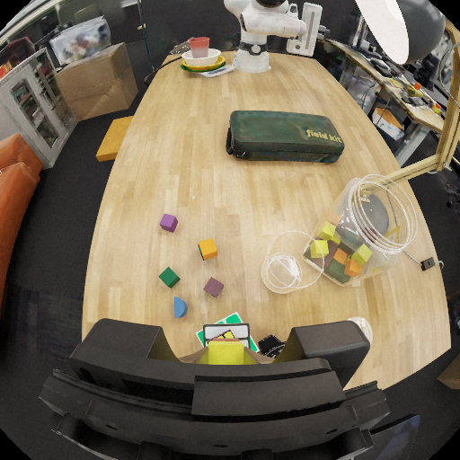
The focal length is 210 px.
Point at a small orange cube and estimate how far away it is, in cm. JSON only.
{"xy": [207, 246], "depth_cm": 34.7}
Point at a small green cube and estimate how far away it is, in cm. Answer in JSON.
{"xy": [172, 276], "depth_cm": 35.0}
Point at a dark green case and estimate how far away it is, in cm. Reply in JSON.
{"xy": [269, 141], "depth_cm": 43.8}
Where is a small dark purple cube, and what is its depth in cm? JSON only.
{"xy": [216, 290], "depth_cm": 34.1}
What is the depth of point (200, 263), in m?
0.387
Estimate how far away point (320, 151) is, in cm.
45.9
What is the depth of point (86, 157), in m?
1.474
